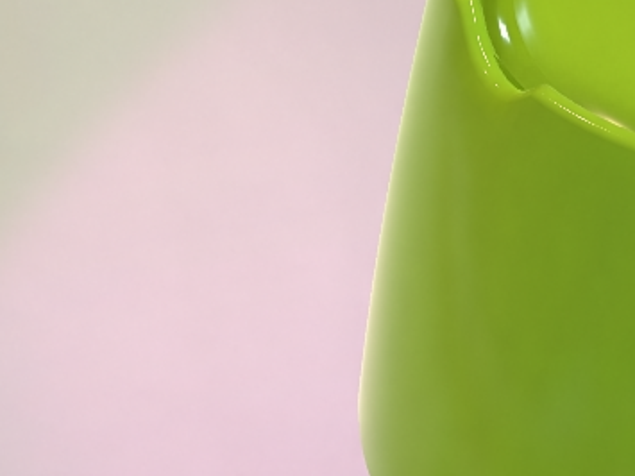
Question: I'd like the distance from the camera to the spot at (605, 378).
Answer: 44.1 centimeters

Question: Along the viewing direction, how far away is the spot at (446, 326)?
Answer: 45.9 centimeters

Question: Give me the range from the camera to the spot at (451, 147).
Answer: 44.9 centimeters

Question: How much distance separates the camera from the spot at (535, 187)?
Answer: 43.6 centimeters

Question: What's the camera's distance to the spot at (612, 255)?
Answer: 43.2 centimeters

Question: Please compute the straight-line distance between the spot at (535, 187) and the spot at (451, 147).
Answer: 1.7 centimeters

